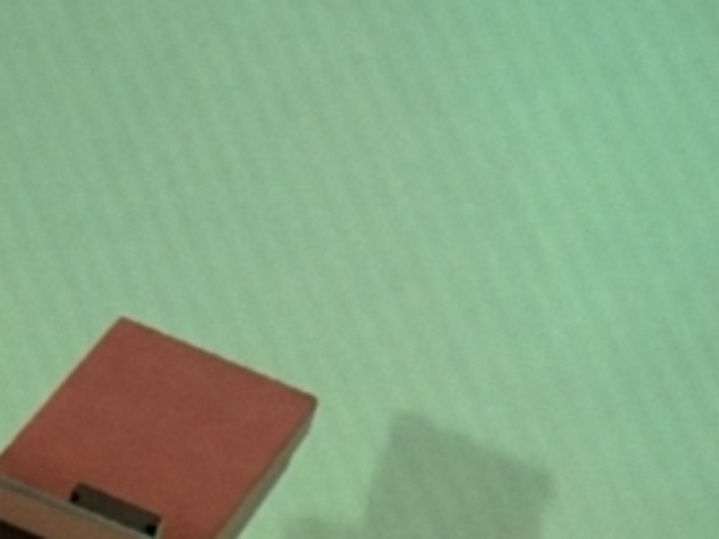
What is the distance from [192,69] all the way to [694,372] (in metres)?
0.084

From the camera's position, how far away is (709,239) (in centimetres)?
70.3

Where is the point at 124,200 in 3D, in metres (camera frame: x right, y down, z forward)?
(-0.026, -0.008, 0.752)

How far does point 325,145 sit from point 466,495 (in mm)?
50

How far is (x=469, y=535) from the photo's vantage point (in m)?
0.707

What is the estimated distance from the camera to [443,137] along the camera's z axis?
0.729 m

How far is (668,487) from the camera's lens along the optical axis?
2.279 ft

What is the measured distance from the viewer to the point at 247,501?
1.859 feet

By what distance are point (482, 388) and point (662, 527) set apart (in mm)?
30

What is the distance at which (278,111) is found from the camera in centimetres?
74.4

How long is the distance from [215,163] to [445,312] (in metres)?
0.040

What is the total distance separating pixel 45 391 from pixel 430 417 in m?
0.053

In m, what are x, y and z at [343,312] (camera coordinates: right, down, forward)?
(-0.002, 0.005, 0.728)

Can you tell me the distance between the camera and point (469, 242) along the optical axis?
0.722 m

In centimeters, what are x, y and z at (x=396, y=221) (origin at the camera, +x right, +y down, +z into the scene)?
(0.4, -0.5, 72.8)

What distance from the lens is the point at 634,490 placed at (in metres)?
0.697

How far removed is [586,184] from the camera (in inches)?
28.17
